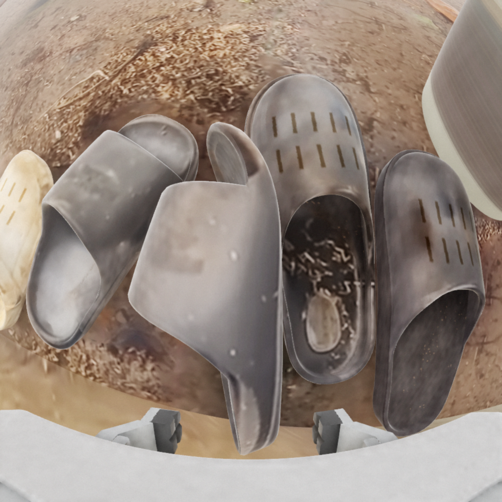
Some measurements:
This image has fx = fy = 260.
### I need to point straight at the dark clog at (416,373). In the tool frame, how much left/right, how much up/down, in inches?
The alignment correction needed for the dark clog at (416,373) in the gripper's own frame is 6.7 inches to the right and 1.0 inches down.

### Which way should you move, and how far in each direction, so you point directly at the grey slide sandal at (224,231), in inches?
Move the gripper 0.4 inches to the left and 3.9 inches up.

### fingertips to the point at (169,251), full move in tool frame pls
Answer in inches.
The hand-frame displacement from the fingertips to the point at (169,251) is 1.6 inches to the left, 3.5 inches up and 0.6 inches forward.

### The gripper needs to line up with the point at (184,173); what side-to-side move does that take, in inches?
It's 2.3 inches to the left.

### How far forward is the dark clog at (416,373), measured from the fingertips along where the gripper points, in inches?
About 3.9 inches.

